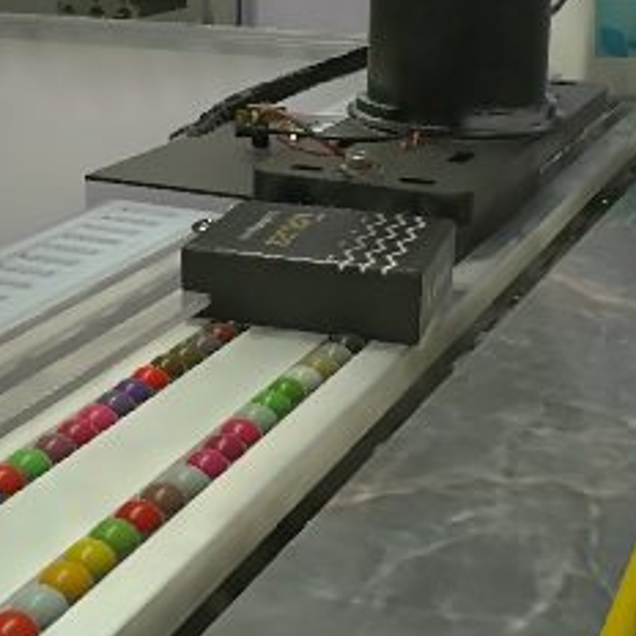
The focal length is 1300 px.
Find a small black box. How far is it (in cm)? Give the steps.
Pixel: (245, 280)
Edge pixels: (181, 257), (452, 284)
Span in the image = sqrt((452 - 181)**2 + (284 - 257)**2) = 272 px
Physical span ~ 6.9 cm
Depth = focal length * physical span / span in the image = 1300 * 6.9 / 272 = 33.0 cm
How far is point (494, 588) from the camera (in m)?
0.198
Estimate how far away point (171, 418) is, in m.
0.269
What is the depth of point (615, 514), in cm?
22.0
